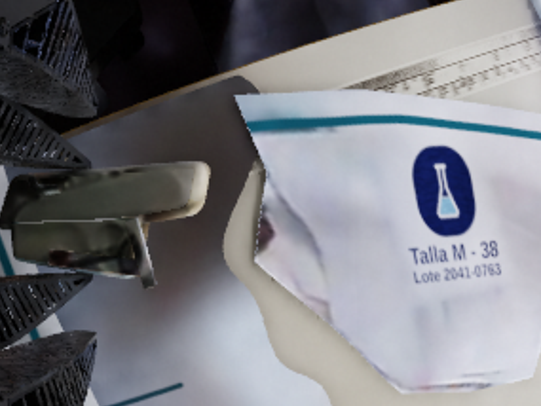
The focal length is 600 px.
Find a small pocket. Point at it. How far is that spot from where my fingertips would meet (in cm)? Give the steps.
Where the fingertips would meet: pixel (92, 223), depth ≈ 19.6 cm
Small pocket: pixel (409, 276), depth ≈ 33.5 cm
Ahead = object depth - fingertip depth = 33.5 - 19.6 = 13.9 cm
Right of the fingertips ≈ 13.0 cm
Down from the fingertips ≈ 3.4 cm
Distance = √(ahead² + right² + down²) = √(13.9² + 13.0² + 3.4²) = 19.3 cm
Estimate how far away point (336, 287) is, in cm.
32.7
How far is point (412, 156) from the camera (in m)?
0.337
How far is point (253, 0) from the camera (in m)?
0.646
